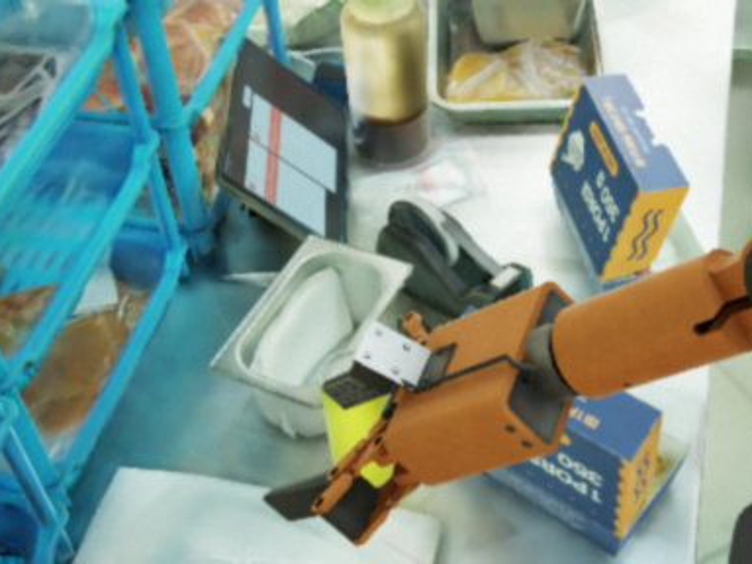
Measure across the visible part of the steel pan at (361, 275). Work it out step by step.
Actual size ≈ 17.2 cm
Edge pixels: (260, 410), (352, 245)
Apparent size = sqrt((352 - 260)^2 + (410 - 245)^2) = 189 px
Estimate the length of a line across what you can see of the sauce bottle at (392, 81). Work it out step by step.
Actual size ≈ 8.4 cm
Edge pixels: (347, 84), (426, 80)
Apparent size = sqrt((426 - 347)^2 + (84 - 80)^2) = 79 px
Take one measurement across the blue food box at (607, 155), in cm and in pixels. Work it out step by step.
Actual size ≈ 19.1 cm
Edge pixels: (579, 84), (650, 264)
Apparent size = sqrt((650 - 579)^2 + (264 - 84)^2) = 193 px
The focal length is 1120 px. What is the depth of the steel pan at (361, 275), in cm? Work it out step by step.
Distance from the camera = focal length * actual size / apparent size = 1120 * 17.2 / 189 = 101.9 cm
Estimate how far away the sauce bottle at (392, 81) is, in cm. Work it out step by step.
Distance from the camera = focal length * actual size / apparent size = 1120 * 8.4 / 79 = 119.1 cm
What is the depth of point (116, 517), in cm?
92.0
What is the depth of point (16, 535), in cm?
90.4
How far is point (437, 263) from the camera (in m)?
1.052
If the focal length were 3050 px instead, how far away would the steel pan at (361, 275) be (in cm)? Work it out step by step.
Distance from the camera = focal length * actual size / apparent size = 3050 * 17.2 / 189 = 277.6 cm
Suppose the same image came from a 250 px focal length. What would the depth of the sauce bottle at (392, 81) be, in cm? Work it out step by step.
Distance from the camera = focal length * actual size / apparent size = 250 * 8.4 / 79 = 26.6 cm
